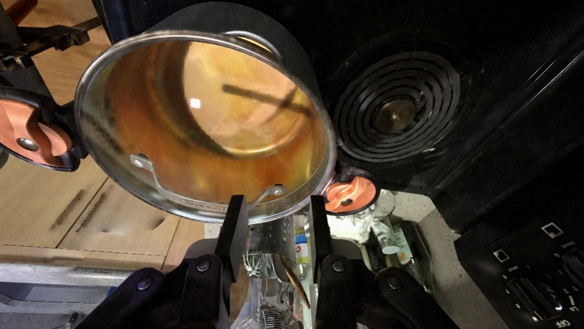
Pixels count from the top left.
### Suppose you drive the end effector forward by 2.9 cm. Would you still come up short of the glass pot lid near (x=150, y=102)? Yes or no?
yes

### Could you estimate how far the whisk near (x=254, y=272) is from the camera? (Unit: centimeters)
approx. 35.4 cm

### Project the fingertip-to-stove knob near (x=525, y=289) vector onto the approach axis: how long is it? (Unit: centimeters)
approx. 6.6 cm

### How far apart sideways are the gripper tips and the stove knob near (x=525, y=289), and in what direction? (Unit: centimeters)
right 30.6 cm

### How much further along its pointing direction must the tool tip go to reach the level of the spot at pixel (x=554, y=317)? (Unit: centimeters)
approx. 3.9 cm

### For the whisk near (x=254, y=272), what's the left/right correction for the gripper? (Unit: centimeters)
left 5.2 cm

### distance gripper fingertips→the spot at pixel (x=265, y=31)? (Unit: centimeters)
approx. 15.5 cm

